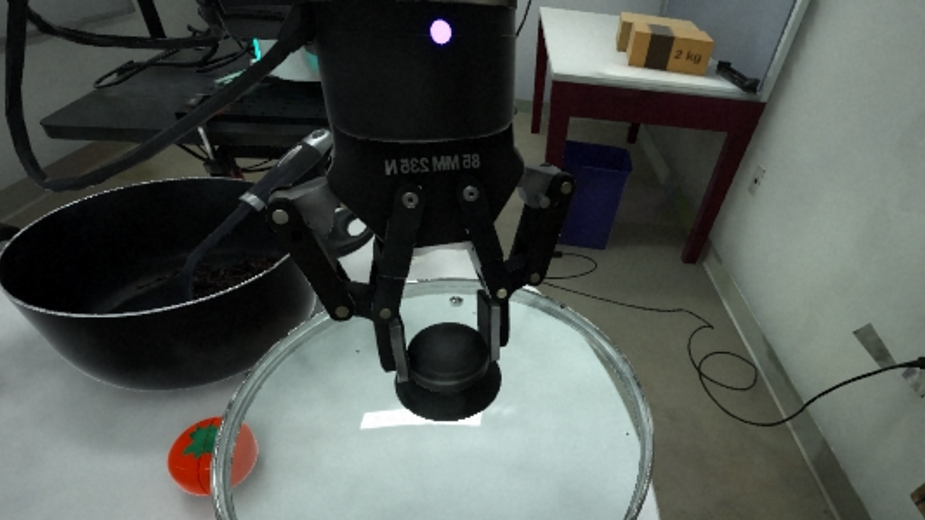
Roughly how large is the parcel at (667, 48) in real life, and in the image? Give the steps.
Physical size: about 31.2 cm
Opposite edges: (628, 43), (711, 54)
Size in the image = sqrt((711 - 628)^2 + (54 - 43)^2) = 84 px
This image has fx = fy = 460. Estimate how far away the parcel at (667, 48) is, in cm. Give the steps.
Distance = focal length * physical size / size in the image = 460 * 31.2 / 84 = 170.9 cm
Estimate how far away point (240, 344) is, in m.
0.425
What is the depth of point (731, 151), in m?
1.736
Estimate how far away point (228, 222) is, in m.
0.490
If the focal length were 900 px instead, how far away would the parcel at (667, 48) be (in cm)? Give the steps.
Distance = focal length * physical size / size in the image = 900 * 31.2 / 84 = 334.3 cm
